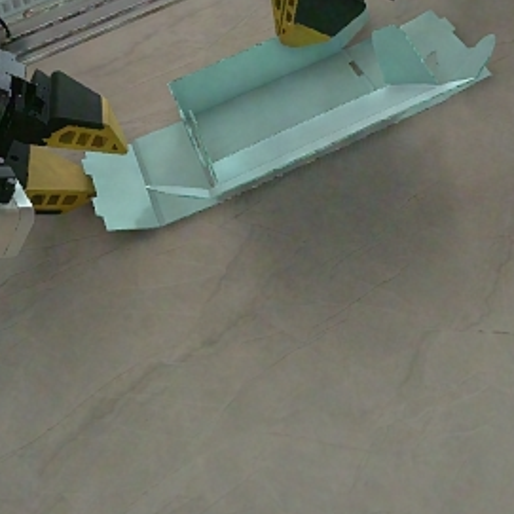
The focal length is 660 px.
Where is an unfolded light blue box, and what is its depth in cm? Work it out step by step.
Position in the image: (266, 90)
Edge pixels: (94, 187), (454, 27)
Size in the image = sqrt((454 - 94)**2 + (187 - 27)**2) = 394 px
Actual size ~ 31.5 cm
Distance = focal length * actual size / size in the image = 660 * 31.5 / 394 = 52.8 cm
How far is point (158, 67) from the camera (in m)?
0.594
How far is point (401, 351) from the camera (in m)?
0.393
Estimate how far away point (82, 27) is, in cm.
65.5
